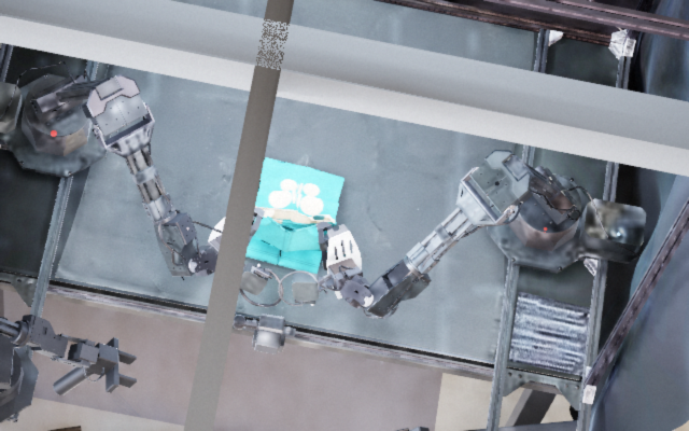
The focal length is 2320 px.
Input: i need the depth for the surface at <685, 264>
(a) 12.5 feet (b) 7.7 feet
Output: a
Input: Please determine how far apart the surface at <171, 87> and the surface at <90, 79> are.
(a) 0.5 feet (b) 0.2 feet
Output: a
Input: For the log: distance between the surface at <628, 420> and the surface at <423, 234>?
(a) 4.4 feet (b) 2.8 feet (c) 1.1 feet (d) 1.8 feet
Output: d
Input: What's the distance to the surface at <423, 234> from the camera position?
(a) 31.0 feet (b) 6.8 feet (c) 14.5 feet
Output: c
